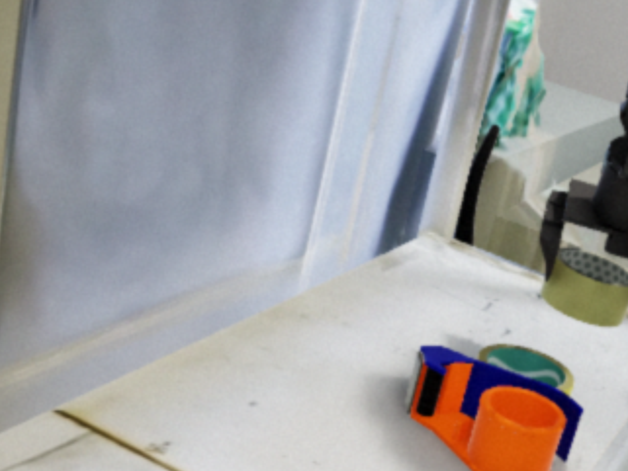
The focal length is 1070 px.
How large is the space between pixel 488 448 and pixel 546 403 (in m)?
0.072

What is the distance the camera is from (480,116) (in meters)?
1.399

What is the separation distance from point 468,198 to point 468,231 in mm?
66

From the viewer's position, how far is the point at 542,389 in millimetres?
938

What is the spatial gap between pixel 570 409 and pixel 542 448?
0.069 metres

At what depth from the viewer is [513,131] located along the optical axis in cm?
210.6

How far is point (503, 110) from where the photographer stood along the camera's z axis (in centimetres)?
200.9

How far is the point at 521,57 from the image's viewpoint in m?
1.990

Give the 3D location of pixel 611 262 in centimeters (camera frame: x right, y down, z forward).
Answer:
(30.9, 2.9, 108.5)

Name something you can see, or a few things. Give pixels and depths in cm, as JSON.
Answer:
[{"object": "metal rack post", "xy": [490, 26], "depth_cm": 134.0}, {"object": "pale yellow tape roll", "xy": [583, 286], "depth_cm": 102.0}]

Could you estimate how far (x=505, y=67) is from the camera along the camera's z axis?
191.6 centimetres

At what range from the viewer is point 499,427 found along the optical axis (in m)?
0.866

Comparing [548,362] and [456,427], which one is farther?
[548,362]

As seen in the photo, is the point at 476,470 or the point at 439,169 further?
the point at 439,169

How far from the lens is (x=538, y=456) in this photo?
0.868 meters

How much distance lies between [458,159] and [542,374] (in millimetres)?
446

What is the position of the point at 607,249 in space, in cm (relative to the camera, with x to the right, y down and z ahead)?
(27.5, 1.3, 97.8)

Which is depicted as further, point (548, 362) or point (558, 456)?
point (548, 362)
